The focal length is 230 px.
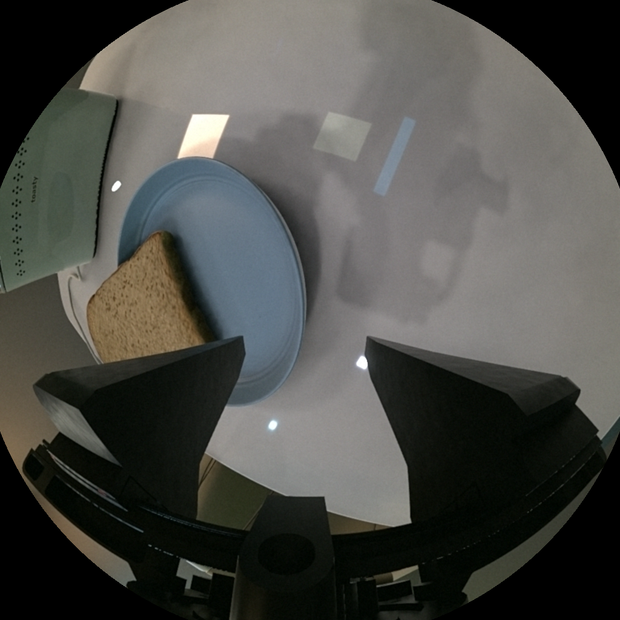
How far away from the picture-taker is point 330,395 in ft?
0.619

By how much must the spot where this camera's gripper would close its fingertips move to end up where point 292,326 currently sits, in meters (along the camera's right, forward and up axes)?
(-0.010, 0.062, 0.003)

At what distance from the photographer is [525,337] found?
120 millimetres

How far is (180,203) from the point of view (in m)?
0.162

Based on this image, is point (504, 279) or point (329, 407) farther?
point (329, 407)

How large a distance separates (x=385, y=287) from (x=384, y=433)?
0.460 feet

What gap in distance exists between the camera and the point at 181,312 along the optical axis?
0.558ft

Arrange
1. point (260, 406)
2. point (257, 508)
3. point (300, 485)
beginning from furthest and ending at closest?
point (257, 508), point (300, 485), point (260, 406)

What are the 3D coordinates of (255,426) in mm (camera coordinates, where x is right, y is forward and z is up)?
(-64, 239, -136)

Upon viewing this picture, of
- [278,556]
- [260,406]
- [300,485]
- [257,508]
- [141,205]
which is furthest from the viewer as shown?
[257,508]

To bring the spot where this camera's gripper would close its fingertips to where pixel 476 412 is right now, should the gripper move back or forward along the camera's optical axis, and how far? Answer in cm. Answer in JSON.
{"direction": "back", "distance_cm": 6.8}

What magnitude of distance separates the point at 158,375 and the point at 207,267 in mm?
148

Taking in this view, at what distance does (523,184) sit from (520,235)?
0.120 ft

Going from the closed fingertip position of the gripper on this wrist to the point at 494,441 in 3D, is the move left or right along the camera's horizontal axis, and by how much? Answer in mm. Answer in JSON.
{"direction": "right", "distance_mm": 37}

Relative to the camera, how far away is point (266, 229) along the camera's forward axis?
0.488 ft

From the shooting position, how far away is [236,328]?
0.187 metres

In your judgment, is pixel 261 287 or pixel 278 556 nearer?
pixel 278 556

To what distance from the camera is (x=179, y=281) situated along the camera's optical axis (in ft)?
0.550

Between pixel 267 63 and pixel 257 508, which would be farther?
pixel 257 508

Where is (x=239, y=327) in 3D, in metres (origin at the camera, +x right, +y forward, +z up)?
(-0.059, 0.186, -0.015)

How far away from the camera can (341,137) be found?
4.65 inches

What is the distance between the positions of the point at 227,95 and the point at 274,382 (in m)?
0.239

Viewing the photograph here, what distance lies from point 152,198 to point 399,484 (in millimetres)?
407

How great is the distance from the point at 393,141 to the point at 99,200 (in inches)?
14.49

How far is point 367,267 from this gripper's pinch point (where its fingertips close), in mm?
71

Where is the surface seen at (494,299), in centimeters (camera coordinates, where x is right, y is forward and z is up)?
(12.7, 12.2, 0.7)

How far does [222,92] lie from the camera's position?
0.400 ft
